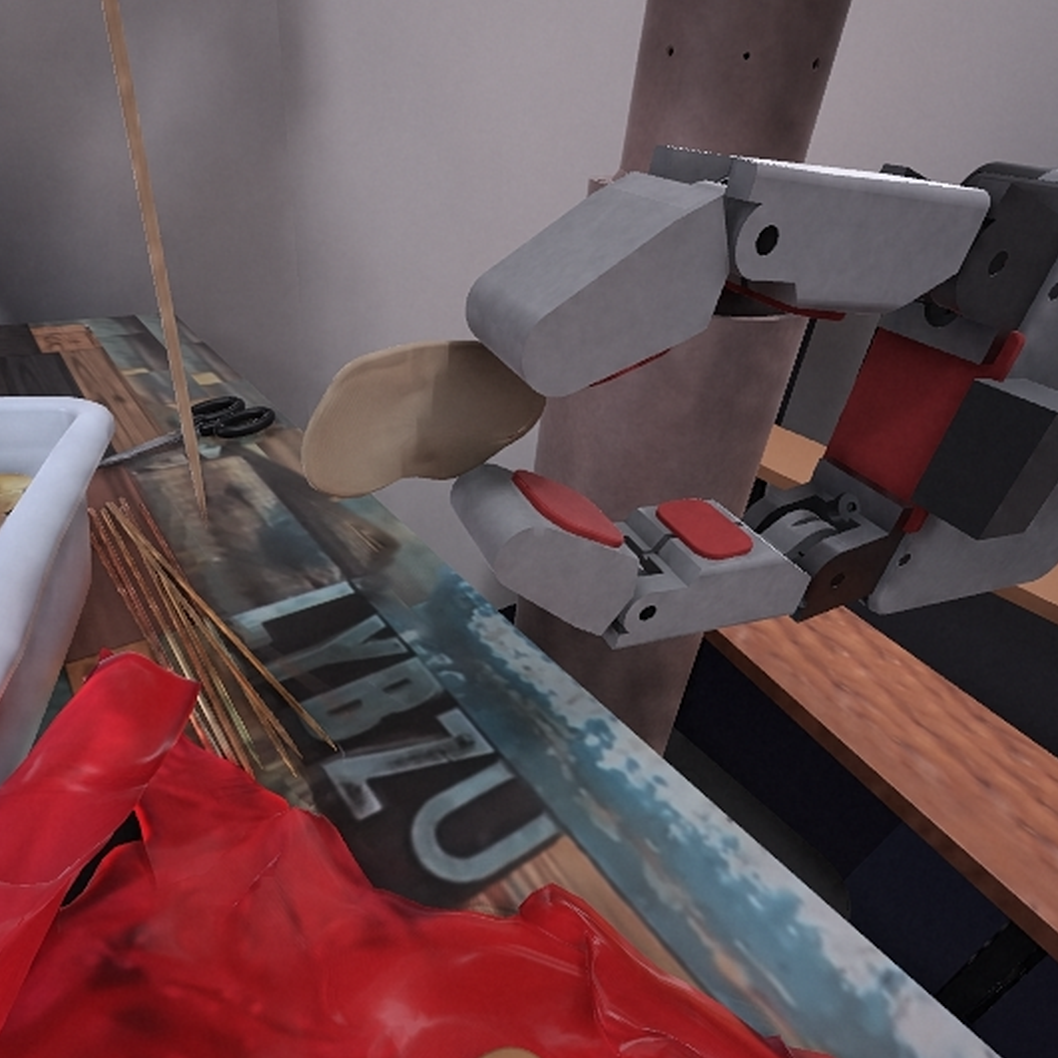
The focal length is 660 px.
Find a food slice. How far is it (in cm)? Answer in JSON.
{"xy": [377, 427], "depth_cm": 16.3}
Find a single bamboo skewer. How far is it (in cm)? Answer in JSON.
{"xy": [132, 116], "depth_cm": 9.6}
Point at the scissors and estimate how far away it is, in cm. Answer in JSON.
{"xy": [264, 417], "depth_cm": 53.3}
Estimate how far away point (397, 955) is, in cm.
20.6
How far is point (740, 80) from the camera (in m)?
0.32
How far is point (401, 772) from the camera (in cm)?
27.4
